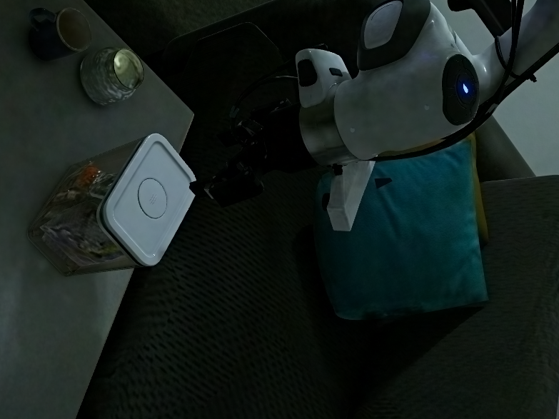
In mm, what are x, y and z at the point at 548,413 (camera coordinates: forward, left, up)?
(1694, -455, -345)

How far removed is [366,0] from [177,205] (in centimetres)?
66.8

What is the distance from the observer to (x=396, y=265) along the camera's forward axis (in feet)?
5.702

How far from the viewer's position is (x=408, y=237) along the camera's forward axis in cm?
172.0

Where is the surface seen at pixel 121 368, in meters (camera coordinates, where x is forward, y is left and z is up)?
(1.443, 0.231, -0.232)

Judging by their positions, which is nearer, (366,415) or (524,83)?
(366,415)

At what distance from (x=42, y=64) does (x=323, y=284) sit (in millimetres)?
685

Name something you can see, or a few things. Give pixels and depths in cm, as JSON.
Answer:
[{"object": "white lid", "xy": [140, 192], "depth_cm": 121.9}, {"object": "candle jar", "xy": [116, 71], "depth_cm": 138.3}, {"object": "clear container", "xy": [74, 243], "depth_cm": 122.7}, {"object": "dark blue mug", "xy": [62, 25], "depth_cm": 134.6}]

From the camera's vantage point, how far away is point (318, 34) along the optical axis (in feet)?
5.978

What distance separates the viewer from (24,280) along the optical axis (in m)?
1.253

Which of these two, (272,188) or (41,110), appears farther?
(272,188)

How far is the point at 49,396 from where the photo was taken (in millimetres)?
1254

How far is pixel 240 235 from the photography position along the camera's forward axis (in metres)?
1.627

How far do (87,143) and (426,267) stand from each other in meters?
0.673

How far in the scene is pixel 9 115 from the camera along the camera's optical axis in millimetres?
1279

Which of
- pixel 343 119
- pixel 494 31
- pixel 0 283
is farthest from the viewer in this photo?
pixel 494 31

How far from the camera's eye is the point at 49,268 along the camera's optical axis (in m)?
1.288

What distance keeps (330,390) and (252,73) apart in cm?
58.3
